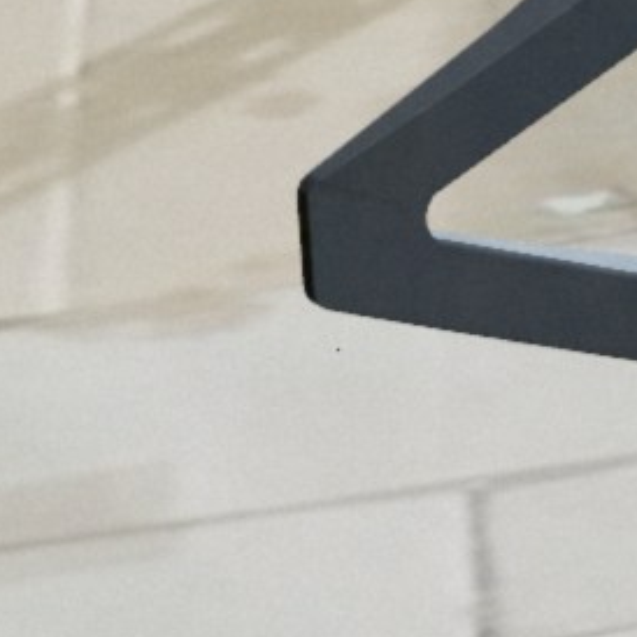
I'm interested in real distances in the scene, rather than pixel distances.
Straight-line distance, pixel <596, 117> to pixel <375, 226>? Write numbers in words.
Fifty-two centimetres.
Straight-line distance, pixel <347, 561> to pixel <212, 217>? Write numbers in words.
Nineteen centimetres.
Straight-line distance, pixel <129, 187> to pixel <624, 287>? Write numbers in words.
Fifty-one centimetres.
Between pixel <129, 187> and pixel <375, 226>, what's closest to the camera?
Pixel <375, 226>.
